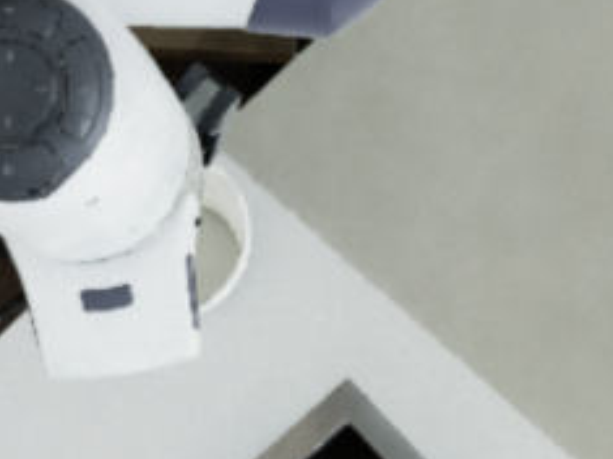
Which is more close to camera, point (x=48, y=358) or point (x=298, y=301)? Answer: Point (x=48, y=358) is nearer.
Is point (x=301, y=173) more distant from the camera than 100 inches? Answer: no
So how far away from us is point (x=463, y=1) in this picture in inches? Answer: Depth: 42.3 inches.
